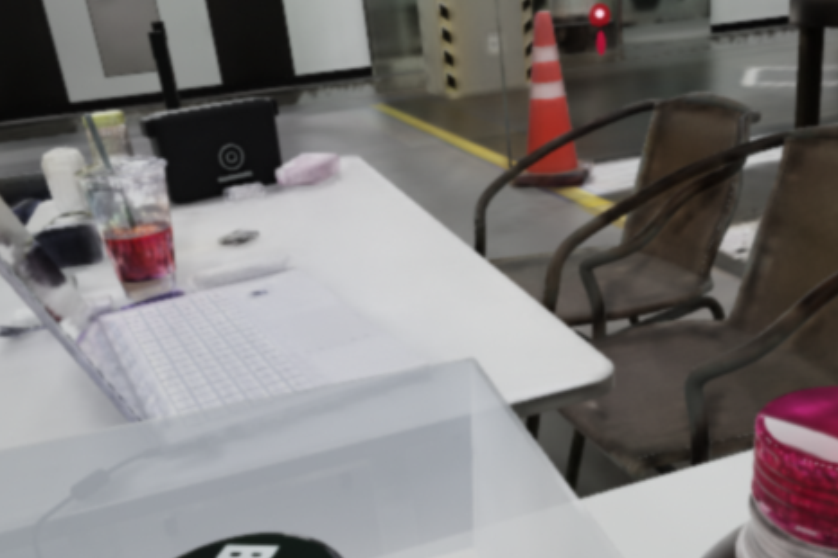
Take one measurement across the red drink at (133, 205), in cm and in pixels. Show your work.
Real span ≈ 8.5 cm
Edge pixels: (90, 209), (168, 202)
Span in the image = √((168 − 90)² + (209 − 202)²) = 78 px
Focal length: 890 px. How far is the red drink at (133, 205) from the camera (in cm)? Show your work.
Depth = focal length × real span / span in the image = 890 × 8.5 / 78 = 97.0 cm
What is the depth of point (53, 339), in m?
0.959
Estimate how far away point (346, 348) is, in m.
0.830
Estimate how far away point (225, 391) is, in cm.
76.2
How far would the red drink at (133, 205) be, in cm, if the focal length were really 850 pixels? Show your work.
Depth = focal length × real span / span in the image = 850 × 8.5 / 78 = 92.6 cm
